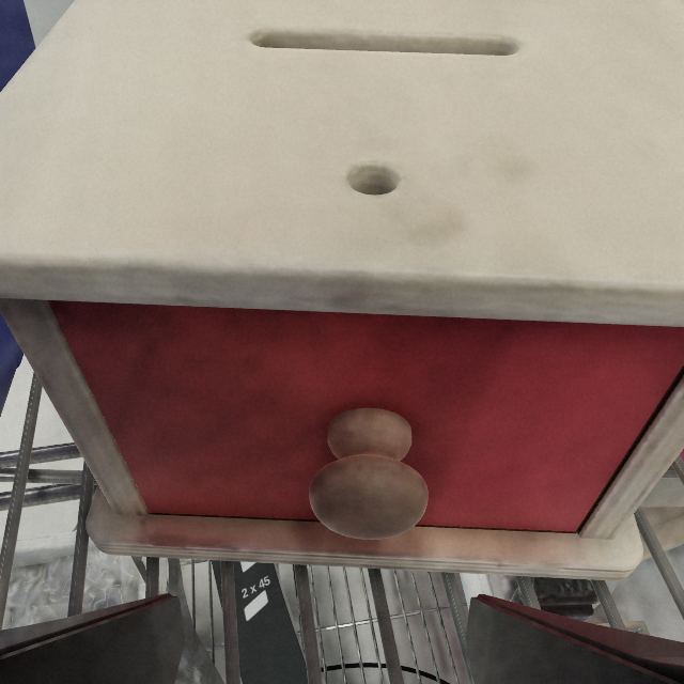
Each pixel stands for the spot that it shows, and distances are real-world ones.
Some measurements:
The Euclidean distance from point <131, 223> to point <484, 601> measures 83 mm.
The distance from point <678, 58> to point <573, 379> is 75 mm.
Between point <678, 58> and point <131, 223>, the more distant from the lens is point <678, 58>.
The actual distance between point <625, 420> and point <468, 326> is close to 45 mm.
